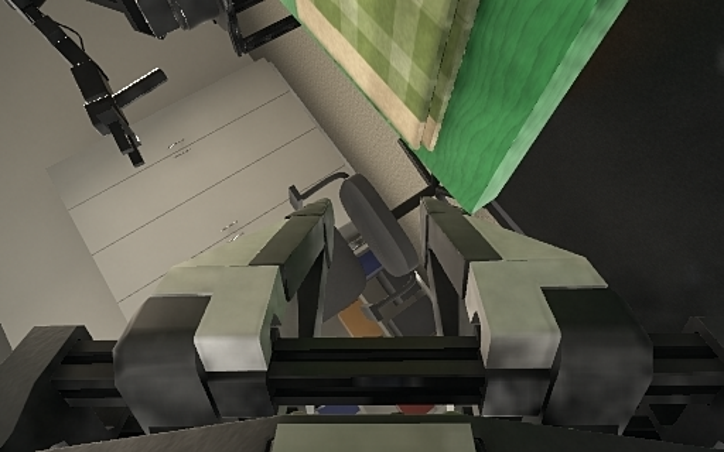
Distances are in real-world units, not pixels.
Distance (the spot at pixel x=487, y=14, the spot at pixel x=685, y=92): 0.10 m
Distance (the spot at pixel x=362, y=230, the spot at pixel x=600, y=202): 1.76 m
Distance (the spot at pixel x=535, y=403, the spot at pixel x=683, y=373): 0.03 m
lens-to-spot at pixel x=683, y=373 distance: 0.08 m
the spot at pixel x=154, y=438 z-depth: 0.06 m
